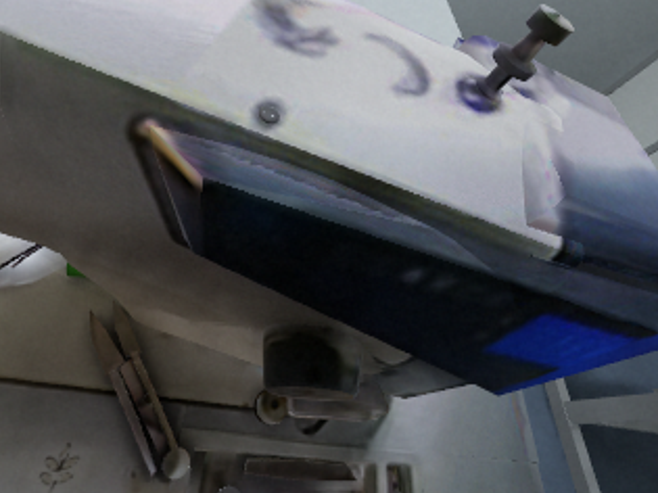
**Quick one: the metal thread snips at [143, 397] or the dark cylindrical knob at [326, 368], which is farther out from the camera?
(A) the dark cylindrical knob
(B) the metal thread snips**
B

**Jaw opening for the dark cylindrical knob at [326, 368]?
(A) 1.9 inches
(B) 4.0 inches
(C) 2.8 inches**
A

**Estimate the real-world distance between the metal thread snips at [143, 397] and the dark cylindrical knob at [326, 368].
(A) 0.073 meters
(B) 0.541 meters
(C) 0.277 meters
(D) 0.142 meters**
D

